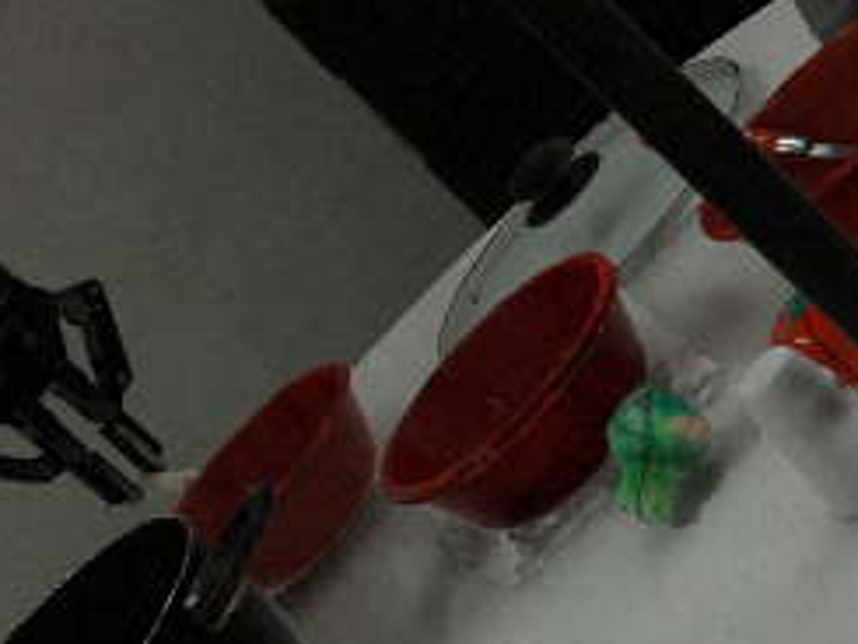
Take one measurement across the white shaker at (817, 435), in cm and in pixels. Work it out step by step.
Physical span ≈ 4.0 cm
Opposite edges: (788, 465), (857, 396)
Apparent span = √((857 - 788)² + (465 - 396)²) = 98 px
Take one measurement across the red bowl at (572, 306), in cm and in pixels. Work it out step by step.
Physical span ≈ 16.0 cm
Opposite edges: (381, 491), (609, 264)
Apparent span = √((609 - 381)² + (491 - 264)²) = 322 px
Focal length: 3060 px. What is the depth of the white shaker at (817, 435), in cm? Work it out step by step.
Distance = focal length · physical span / apparent span = 3060 · 4.0 / 98 = 124.9 cm
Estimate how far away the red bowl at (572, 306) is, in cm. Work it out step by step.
Distance = focal length · physical span / apparent span = 3060 · 16.0 / 322 = 152.0 cm
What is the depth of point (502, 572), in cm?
150.1
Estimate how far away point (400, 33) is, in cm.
204.4
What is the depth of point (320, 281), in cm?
275.1
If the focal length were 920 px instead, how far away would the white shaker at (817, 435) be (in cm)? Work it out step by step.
Distance = focal length · physical span / apparent span = 920 · 4.0 / 98 = 37.6 cm
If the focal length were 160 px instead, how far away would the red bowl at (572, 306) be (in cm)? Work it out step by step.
Distance = focal length · physical span / apparent span = 160 · 16.0 / 322 = 8.0 cm
